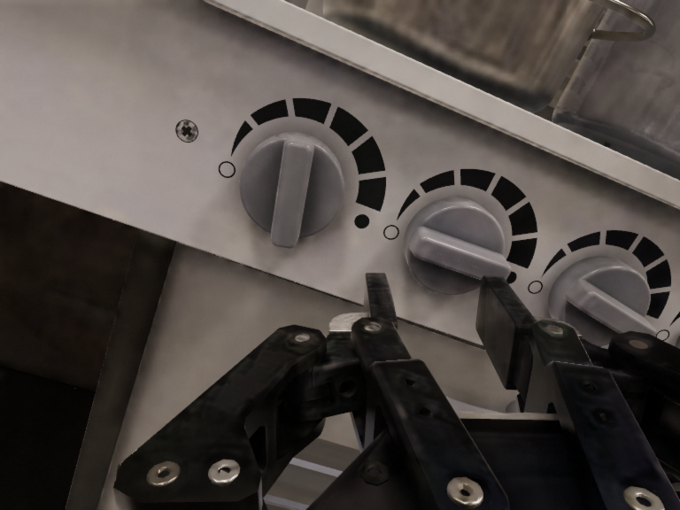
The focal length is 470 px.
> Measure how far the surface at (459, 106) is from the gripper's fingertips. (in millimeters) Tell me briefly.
About 68 millimeters from the surface at (459, 106).
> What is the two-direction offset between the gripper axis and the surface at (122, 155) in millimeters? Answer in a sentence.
Move 117 millimeters to the left and 46 millimeters up to align with the surface at (122, 155).
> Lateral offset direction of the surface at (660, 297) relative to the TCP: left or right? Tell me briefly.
Right, that's it.
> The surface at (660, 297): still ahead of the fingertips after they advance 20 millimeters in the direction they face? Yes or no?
Yes.
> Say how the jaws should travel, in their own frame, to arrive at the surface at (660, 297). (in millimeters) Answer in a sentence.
In the end effector's own frame, reaching the surface at (660, 297) takes a move of 113 millimeters to the right, 20 millimeters down and 45 millimeters forward.
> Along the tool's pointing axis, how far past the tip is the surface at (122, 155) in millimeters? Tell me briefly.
Something like 28 millimeters.
